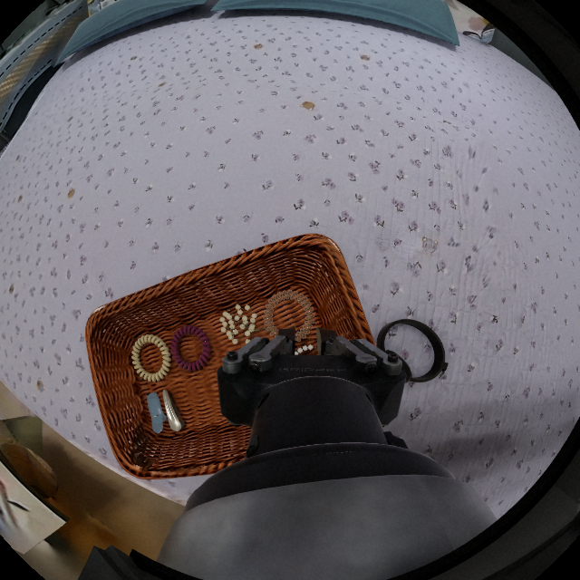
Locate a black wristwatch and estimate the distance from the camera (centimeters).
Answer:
(439,348), 24.9 centimeters

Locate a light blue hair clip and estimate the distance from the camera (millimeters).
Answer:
[151, 399], 256 millimeters

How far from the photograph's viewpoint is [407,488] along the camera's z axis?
0.03 m

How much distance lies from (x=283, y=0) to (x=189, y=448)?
88.4cm

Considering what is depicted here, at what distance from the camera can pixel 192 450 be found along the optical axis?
220 mm

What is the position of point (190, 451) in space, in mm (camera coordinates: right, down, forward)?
(-102, 166, 219)

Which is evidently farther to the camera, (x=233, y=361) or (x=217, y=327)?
(x=217, y=327)

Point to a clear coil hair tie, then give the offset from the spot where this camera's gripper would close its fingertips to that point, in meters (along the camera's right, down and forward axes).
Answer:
(298, 337), offset (-0.005, 0.014, 0.030)

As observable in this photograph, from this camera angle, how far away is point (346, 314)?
0.23m

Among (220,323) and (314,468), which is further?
(220,323)

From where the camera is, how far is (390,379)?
0.11 m

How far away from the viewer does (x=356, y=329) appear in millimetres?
222

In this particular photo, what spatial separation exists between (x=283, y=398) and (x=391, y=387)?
5.4 cm

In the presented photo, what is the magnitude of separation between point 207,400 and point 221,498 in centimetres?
26.0

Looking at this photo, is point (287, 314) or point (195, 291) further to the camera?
point (287, 314)

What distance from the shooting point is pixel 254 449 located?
62mm

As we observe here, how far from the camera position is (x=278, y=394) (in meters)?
0.09

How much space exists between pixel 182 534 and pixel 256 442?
39 mm

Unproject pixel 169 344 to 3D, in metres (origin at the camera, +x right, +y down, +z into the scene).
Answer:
(-0.141, 0.064, 0.277)

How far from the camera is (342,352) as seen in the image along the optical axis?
145 mm

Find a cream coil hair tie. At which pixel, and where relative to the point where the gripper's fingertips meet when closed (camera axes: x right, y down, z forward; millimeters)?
[135, 356], offset (-201, 45, 36)

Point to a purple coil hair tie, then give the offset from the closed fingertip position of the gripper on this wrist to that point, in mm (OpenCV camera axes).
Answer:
(184, 329), offset (-131, 8, 36)
